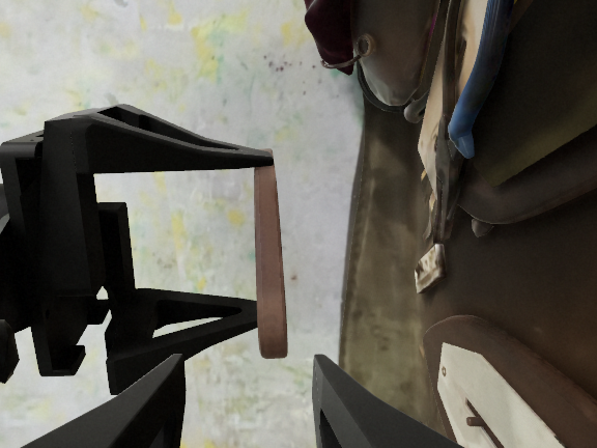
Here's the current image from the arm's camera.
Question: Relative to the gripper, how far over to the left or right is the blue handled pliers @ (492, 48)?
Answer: Around 12 centimeters right.

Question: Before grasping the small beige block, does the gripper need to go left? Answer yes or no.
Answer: No

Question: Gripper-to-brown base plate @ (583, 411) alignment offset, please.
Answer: 14 centimeters right and 6 centimeters down should do it.

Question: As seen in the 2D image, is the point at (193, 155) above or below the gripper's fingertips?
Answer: In the 2D image, the point at (193, 155) is above the gripper's fingertips.

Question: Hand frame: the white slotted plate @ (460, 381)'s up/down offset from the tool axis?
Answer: 12 centimeters down in the wrist view.

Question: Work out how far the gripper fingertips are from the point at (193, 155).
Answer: 9 centimeters from the fingertips.

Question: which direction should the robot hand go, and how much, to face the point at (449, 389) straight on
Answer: About 14 centimeters right and 14 centimeters down.

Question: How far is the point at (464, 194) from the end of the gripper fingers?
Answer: 24 centimeters from the fingertips.

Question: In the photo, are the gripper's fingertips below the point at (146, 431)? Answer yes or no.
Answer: No.

